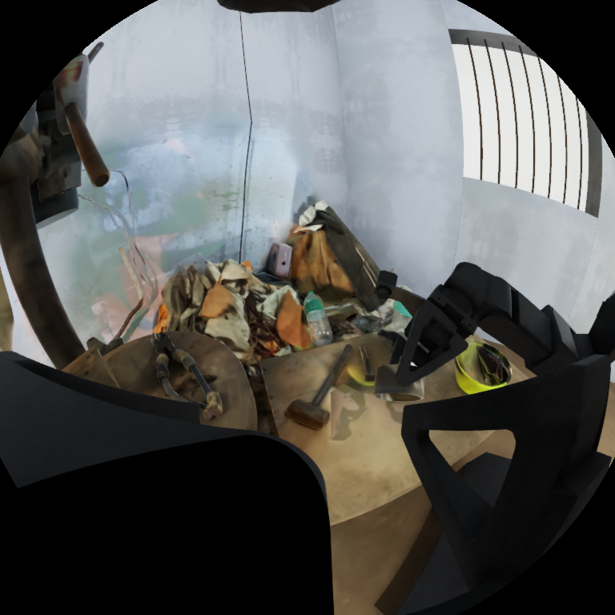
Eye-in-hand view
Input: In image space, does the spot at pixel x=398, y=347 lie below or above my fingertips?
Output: above
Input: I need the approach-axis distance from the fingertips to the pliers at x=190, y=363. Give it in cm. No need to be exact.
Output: 21
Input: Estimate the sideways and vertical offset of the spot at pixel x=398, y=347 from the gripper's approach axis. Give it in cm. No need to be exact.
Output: 12 right; 1 up
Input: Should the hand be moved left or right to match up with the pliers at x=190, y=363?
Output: left
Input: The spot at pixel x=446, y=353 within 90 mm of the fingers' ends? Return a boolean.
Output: false
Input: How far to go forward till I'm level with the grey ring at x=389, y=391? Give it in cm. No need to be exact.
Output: 12
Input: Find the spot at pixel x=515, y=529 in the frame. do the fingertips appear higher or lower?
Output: higher
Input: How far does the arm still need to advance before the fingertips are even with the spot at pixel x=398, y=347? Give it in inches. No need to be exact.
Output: 8
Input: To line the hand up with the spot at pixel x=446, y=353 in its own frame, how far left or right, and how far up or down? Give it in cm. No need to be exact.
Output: 14 right; 1 up
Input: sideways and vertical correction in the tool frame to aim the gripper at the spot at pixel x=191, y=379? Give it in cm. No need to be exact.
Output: 16 left; 4 down
